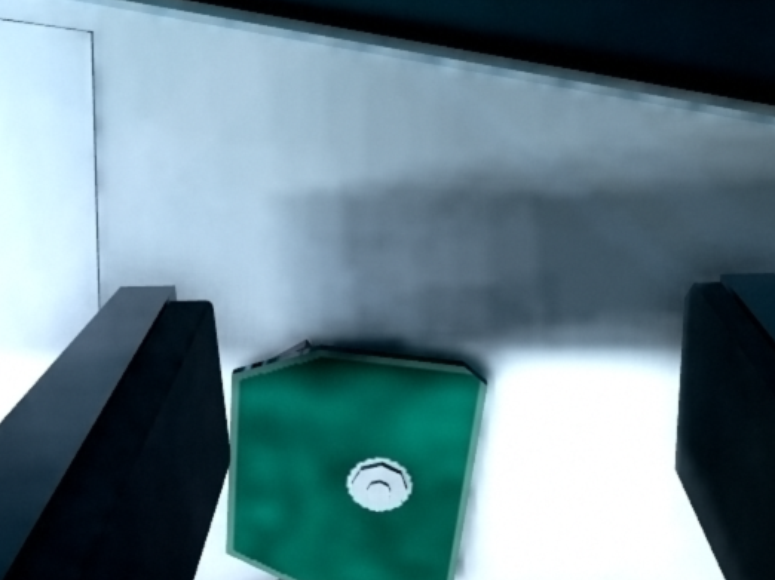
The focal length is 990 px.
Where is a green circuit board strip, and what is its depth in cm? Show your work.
Location: (349, 422)
Edge pixels: (227, 520), (462, 527)
Size in the image = √((462 - 227)² + (527 - 520)²) = 235 px
Real size ≈ 2.4 cm
Distance = focal length · real size / size in the image = 990 · 2.4 / 235 = 10.1 cm
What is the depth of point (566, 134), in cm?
8.5
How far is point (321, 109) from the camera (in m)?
0.08
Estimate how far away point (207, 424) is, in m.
0.07
